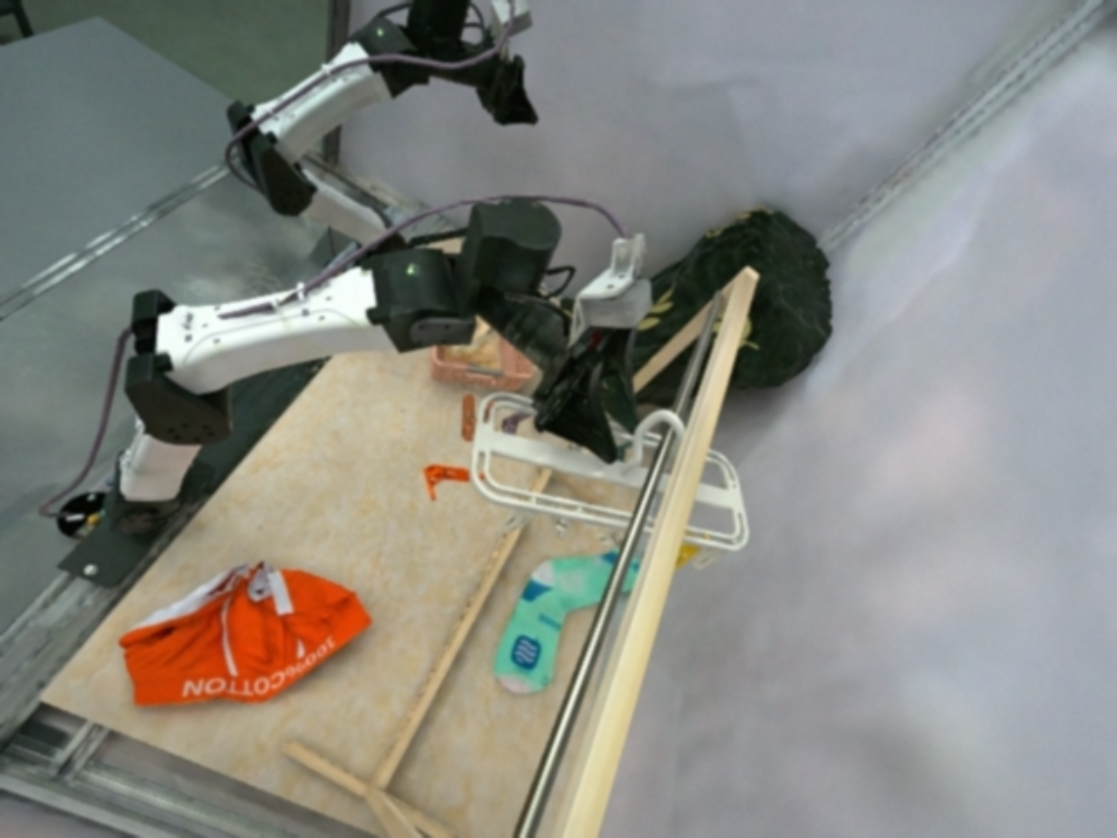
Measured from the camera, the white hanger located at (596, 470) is 51.6 cm away.
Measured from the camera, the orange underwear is 67.4 cm away.
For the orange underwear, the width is 18.2 cm.
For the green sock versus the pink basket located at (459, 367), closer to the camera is the green sock.
